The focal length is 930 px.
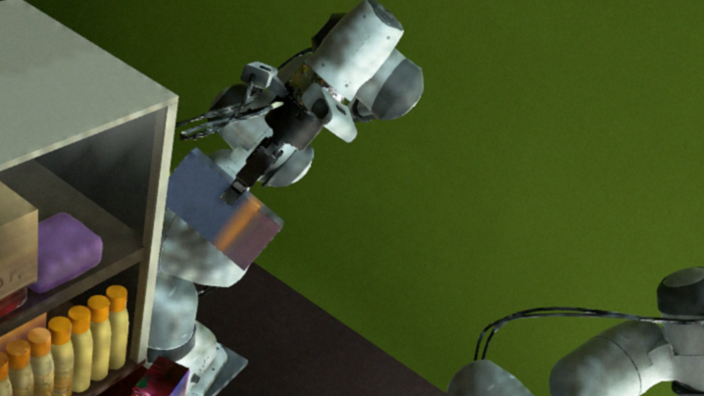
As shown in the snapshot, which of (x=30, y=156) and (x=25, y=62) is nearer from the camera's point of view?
(x=30, y=156)

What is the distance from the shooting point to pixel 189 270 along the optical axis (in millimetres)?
1462

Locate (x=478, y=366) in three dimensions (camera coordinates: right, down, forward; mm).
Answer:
(185, 244, 1350)

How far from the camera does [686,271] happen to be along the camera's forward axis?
137.1cm

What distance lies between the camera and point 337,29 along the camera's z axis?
4.254 feet

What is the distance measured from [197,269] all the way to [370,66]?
42.9cm

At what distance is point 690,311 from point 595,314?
0.485 feet

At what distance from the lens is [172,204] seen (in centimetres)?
134.4

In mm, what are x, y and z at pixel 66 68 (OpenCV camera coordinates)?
(-321, -146, 1047)

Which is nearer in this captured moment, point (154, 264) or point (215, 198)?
point (154, 264)

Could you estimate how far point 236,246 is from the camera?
4.439ft

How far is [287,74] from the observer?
159.0cm

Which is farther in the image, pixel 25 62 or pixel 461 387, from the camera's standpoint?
pixel 461 387

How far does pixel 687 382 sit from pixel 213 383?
0.832 meters

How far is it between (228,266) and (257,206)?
0.511ft

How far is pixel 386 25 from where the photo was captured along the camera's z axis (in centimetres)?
128.5

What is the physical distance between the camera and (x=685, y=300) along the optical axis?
4.384 ft

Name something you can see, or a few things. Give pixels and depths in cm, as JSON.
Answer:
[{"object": "blue carton", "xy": [235, 236], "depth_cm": 135.1}, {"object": "red carton", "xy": [165, 386], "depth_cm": 123.3}]
